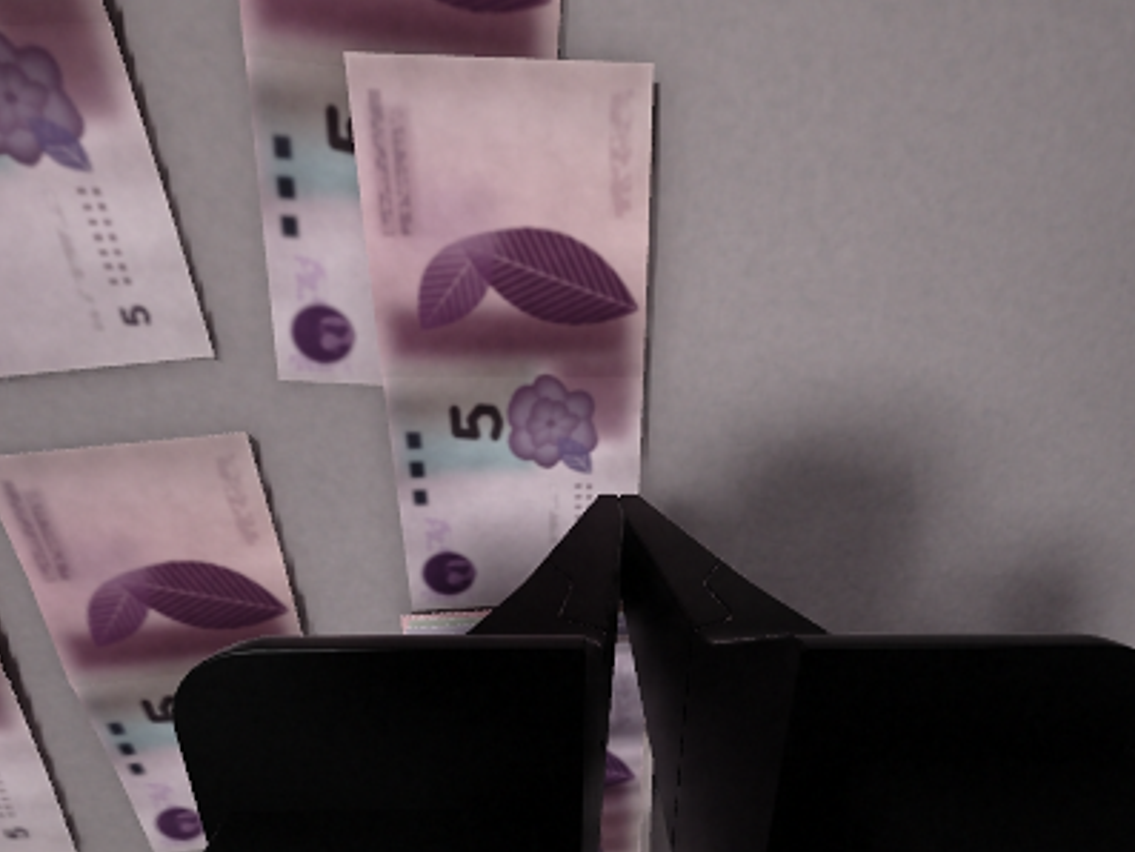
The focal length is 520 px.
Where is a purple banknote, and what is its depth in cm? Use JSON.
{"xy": [478, 144], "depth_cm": 11.0}
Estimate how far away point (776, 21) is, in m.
0.113
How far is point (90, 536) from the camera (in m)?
0.131
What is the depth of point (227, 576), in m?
0.137
